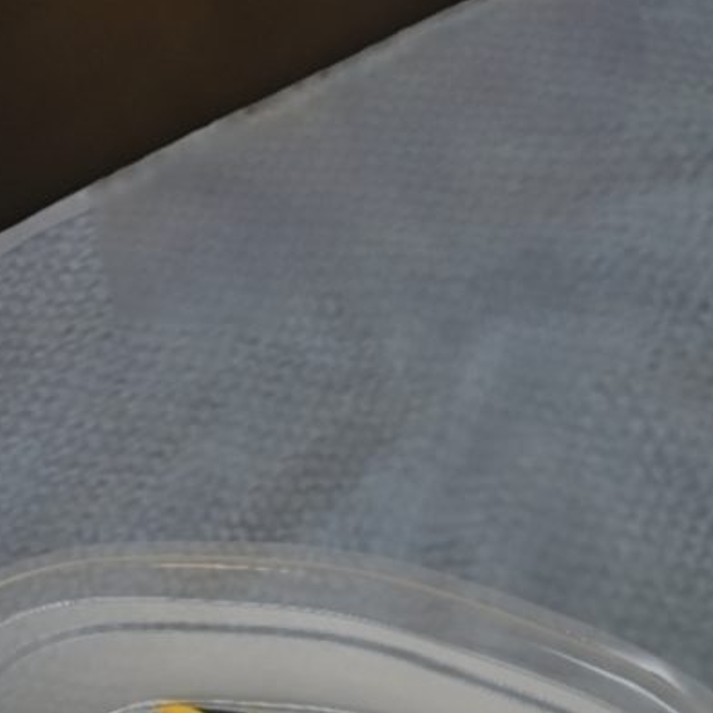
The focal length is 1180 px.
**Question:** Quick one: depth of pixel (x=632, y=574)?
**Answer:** 25.1 centimeters.

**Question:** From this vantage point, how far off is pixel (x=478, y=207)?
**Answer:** 28.8 centimeters.

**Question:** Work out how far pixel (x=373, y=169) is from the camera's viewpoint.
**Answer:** 29.9 centimeters.

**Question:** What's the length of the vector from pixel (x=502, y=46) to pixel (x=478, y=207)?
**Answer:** 5.1 centimeters.

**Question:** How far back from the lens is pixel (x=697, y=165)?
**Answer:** 28.5 centimeters.

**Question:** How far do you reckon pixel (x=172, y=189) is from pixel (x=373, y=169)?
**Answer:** 5.3 centimeters.

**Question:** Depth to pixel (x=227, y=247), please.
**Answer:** 30.0 centimeters.

